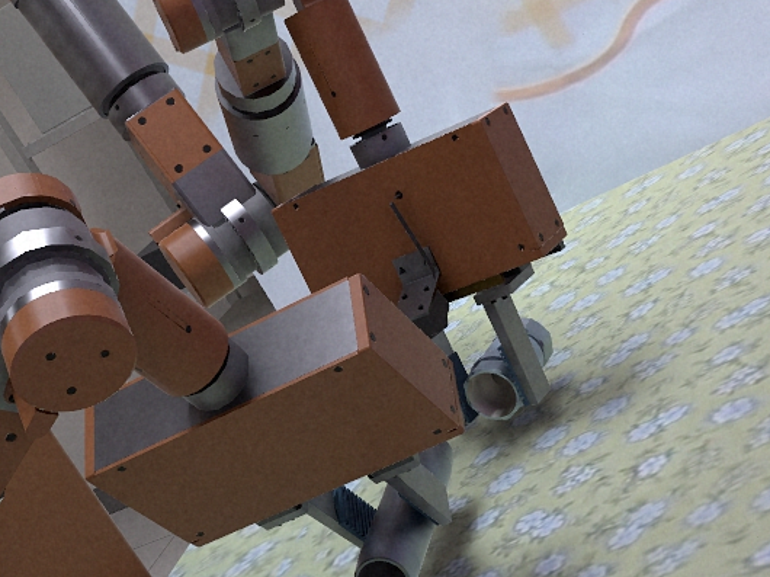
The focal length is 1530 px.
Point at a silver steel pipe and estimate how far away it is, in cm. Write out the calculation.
Position in the image: (397, 539)
Edge pixels: (366, 538), (423, 560)
Apparent span = √((423 - 366)² + (560 - 538)²) = 61 px
Actual span ≈ 3.1 cm
Depth = focal length × actual span / apparent span = 1530 × 3.1 / 61 = 77.8 cm
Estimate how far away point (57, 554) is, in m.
1.024
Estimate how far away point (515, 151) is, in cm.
88.4
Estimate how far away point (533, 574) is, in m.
0.775
